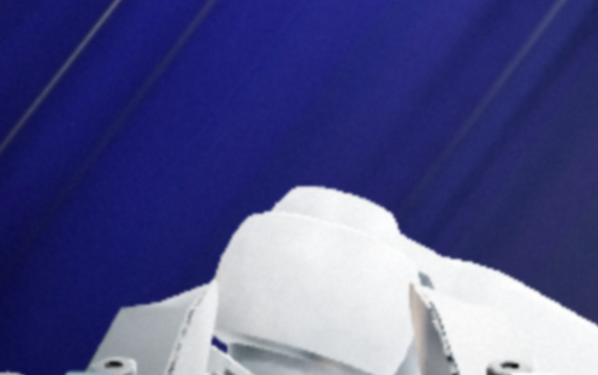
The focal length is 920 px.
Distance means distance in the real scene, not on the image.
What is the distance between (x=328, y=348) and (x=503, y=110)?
103.6cm

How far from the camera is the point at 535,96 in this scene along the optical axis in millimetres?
1369

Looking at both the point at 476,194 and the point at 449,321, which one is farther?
the point at 476,194

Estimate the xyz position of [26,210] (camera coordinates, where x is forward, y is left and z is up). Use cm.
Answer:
(150.3, 44.1, -3.7)

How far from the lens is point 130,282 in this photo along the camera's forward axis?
4.735ft

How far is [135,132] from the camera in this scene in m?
1.474

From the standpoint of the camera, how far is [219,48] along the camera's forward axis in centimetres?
148.2

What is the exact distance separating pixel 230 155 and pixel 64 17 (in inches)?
15.97

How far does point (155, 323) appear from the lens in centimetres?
14.0

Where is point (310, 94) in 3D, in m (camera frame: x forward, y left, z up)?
(1.468, -0.018, 0.148)

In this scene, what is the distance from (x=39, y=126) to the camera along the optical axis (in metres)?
1.520

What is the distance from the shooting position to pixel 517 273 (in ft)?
4.262

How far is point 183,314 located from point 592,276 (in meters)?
1.239

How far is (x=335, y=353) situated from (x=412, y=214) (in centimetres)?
98.1

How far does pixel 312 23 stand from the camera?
1.500 meters

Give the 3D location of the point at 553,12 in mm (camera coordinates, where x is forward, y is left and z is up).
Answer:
(1398, -386, 265)

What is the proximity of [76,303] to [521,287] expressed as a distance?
1.088 m

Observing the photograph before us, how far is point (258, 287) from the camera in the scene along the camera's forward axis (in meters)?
0.386
